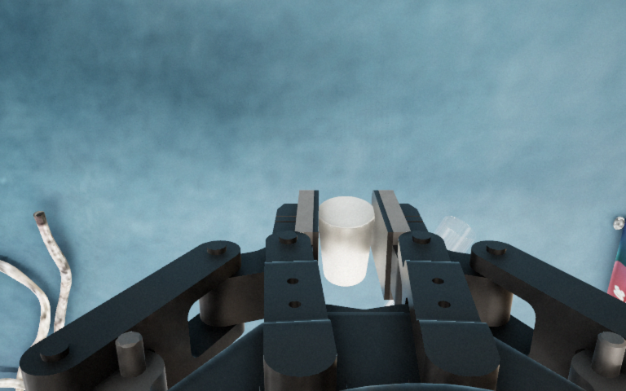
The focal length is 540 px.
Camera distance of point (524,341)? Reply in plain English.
Somewhere near 5.3 inches.

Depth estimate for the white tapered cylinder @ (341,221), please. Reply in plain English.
It's about 7.0 inches away.

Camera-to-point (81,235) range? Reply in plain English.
I'd say 11.8 inches.

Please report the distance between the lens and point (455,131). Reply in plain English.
I'd estimate 10.5 inches.

